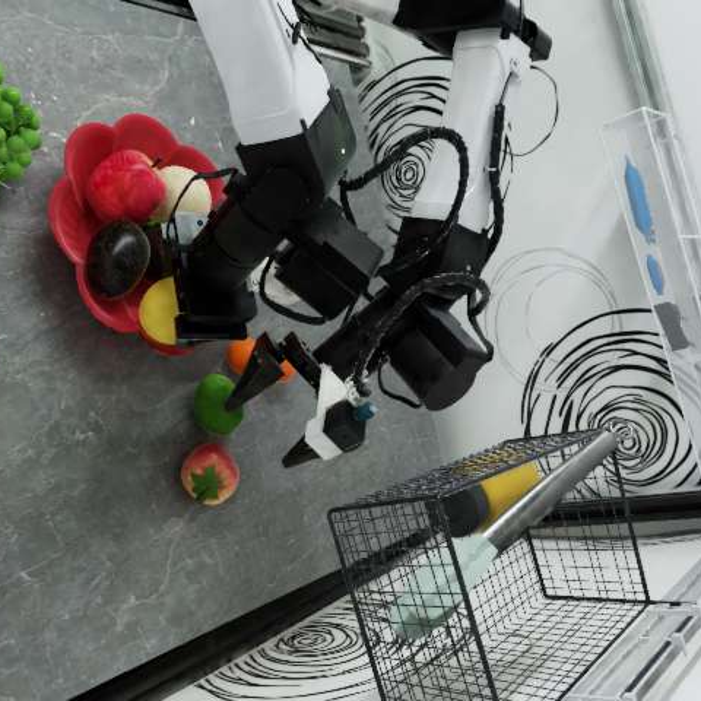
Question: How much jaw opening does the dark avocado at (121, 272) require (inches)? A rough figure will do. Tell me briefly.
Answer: Somewhere near 3 inches.

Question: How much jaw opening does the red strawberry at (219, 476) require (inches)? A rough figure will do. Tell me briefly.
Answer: Somewhere near 2 inches.

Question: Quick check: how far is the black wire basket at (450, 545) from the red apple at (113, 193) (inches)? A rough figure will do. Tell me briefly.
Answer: Around 19 inches.

